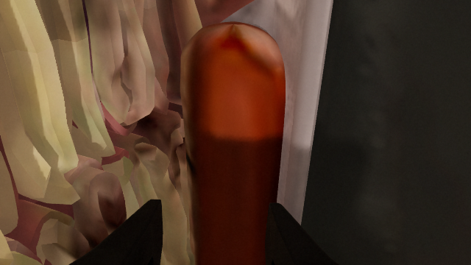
Up/down to aim the jaws at the orange sausage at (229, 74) (camera frame) = Up.
the orange sausage along-axis offset from the jaw tips = 10 mm.
offset from gripper axis to point (129, 98) = Left by 21 mm, up by 31 mm.
